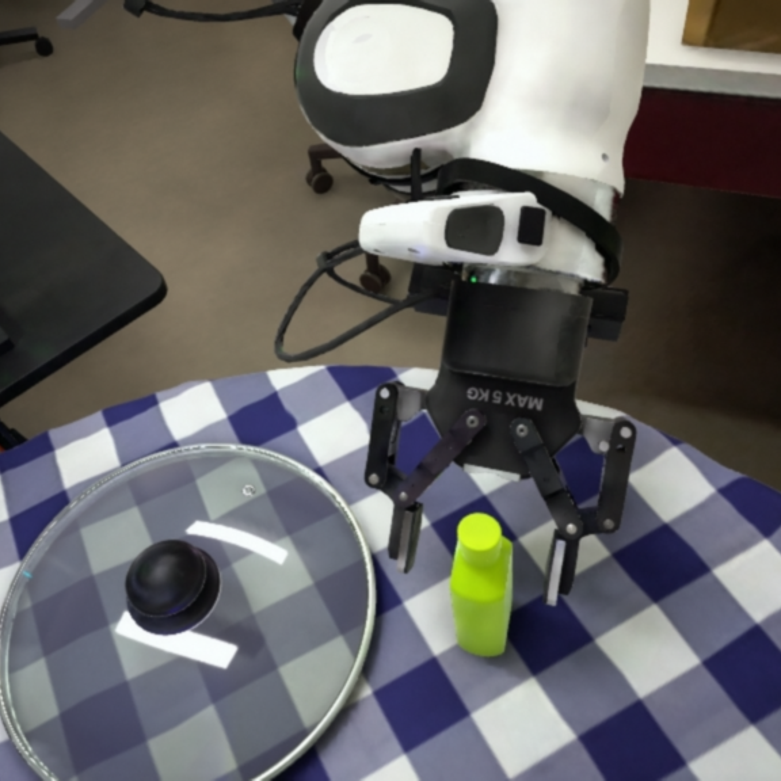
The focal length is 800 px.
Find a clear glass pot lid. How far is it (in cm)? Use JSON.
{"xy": [201, 631], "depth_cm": 47.7}
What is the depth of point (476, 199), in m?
0.365
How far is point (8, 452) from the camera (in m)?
0.621
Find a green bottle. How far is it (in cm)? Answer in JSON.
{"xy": [483, 628], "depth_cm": 44.2}
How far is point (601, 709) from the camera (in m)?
0.450
